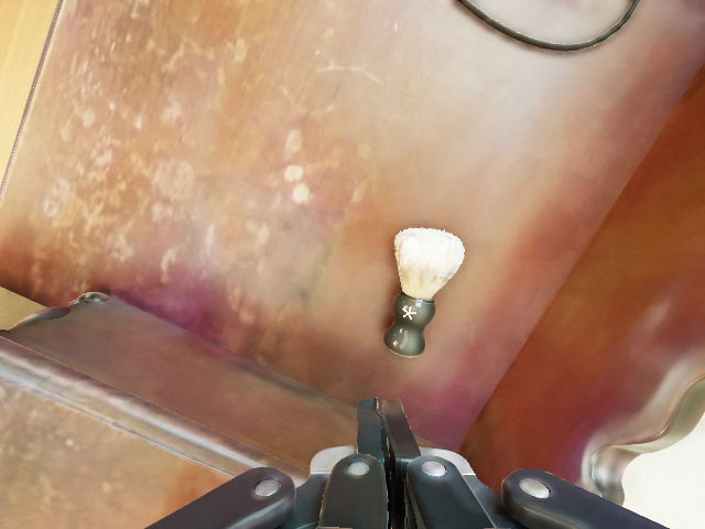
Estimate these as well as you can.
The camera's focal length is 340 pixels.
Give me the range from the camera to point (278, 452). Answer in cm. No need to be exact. 23 cm
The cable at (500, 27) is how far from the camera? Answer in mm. 254 mm
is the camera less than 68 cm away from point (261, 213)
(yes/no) yes
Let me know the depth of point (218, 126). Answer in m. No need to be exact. 0.27 m
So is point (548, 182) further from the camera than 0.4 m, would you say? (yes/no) no
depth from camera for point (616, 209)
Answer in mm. 279 mm
